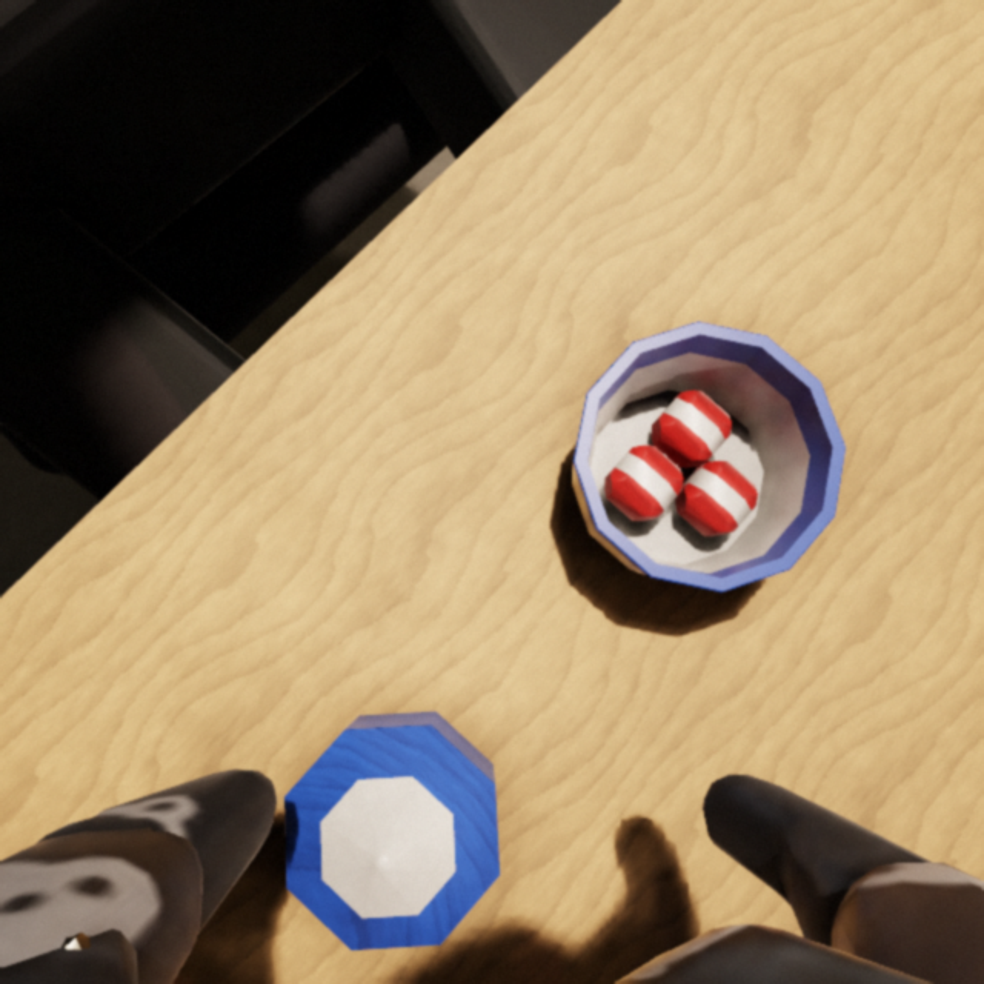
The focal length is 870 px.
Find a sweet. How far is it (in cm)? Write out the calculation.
Pixel: (704, 508)
Opposite edges: (693, 526), (739, 472)
Size in the image = √((739 − 693)² + (526 − 472)²) = 71 px
True size ≈ 1.4 cm
Depth = focal length × true size ÷ size in the image = 870 × 1.4 ÷ 71 = 17.2 cm
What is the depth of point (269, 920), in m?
0.174
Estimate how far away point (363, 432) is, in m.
0.187
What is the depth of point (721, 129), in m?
0.198
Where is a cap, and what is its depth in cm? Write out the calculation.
Pixel: (392, 823)
Opposite edges: (286, 836), (497, 825)
Size in the image = √((497 − 286)² + (836 − 825)²) = 211 px
True size ≈ 3.7 cm
Depth = focal length × true size ÷ size in the image = 870 × 3.7 ÷ 211 = 15.3 cm
